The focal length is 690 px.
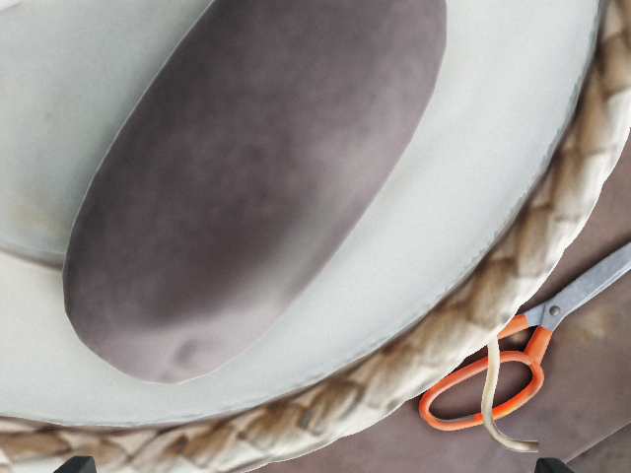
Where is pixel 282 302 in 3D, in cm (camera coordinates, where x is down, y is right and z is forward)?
(1.4, -0.7, 15.1)

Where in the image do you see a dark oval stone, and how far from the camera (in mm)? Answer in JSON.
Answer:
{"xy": [191, 240], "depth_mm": 143}

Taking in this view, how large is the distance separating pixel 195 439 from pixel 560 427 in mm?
392

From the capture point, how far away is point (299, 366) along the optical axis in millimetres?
176

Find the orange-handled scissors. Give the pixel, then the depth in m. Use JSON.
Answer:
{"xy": [585, 289], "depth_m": 0.484}

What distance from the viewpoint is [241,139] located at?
14.1 cm

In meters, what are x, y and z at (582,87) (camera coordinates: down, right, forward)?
(-0.037, 0.066, 0.170)

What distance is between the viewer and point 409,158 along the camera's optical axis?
172 millimetres

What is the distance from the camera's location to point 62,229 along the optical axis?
17.3cm

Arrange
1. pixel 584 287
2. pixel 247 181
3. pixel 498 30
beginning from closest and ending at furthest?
pixel 247 181, pixel 498 30, pixel 584 287

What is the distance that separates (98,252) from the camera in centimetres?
14.6

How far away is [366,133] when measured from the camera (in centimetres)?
14.3

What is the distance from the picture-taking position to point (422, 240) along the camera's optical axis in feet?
0.570

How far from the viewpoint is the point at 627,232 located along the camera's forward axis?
48.8 centimetres

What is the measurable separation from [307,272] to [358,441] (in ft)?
1.225

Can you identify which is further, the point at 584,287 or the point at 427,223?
the point at 584,287

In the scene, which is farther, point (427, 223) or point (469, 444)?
point (469, 444)

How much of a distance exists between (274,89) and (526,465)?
43.8cm

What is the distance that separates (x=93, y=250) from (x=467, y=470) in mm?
418
